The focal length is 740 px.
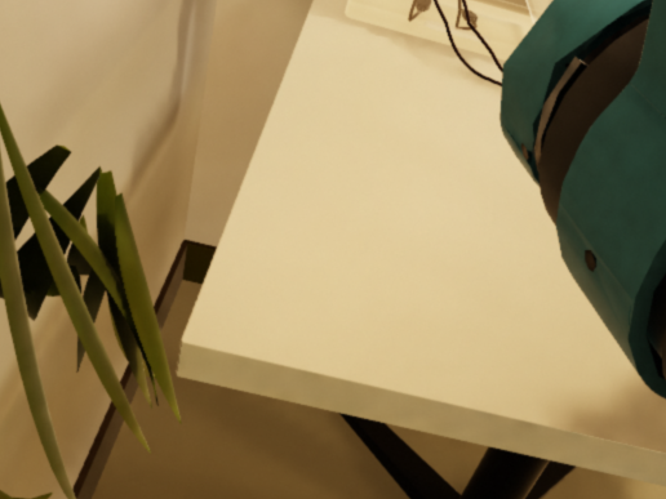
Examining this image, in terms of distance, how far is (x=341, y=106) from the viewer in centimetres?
56.2

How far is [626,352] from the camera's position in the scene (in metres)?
0.16

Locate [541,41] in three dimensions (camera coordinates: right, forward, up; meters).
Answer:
(0.056, 0.193, 0.056)

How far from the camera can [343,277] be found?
1.345 feet

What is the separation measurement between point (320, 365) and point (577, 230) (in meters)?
0.21

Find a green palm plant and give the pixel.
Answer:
[132,304]

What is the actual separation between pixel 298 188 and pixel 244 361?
0.15 metres

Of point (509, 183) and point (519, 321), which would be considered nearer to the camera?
point (519, 321)

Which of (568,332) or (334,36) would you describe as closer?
(568,332)

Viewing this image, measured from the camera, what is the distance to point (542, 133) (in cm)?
18.9

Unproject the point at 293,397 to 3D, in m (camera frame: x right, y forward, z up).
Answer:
(-0.019, 0.366, -0.072)

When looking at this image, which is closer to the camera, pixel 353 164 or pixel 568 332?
pixel 568 332

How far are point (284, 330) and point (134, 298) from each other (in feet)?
0.36

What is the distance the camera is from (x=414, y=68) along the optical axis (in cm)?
64.8

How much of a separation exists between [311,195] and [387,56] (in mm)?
247

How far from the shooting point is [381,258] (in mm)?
430

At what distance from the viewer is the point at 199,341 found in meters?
0.35

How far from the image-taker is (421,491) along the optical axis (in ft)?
3.79
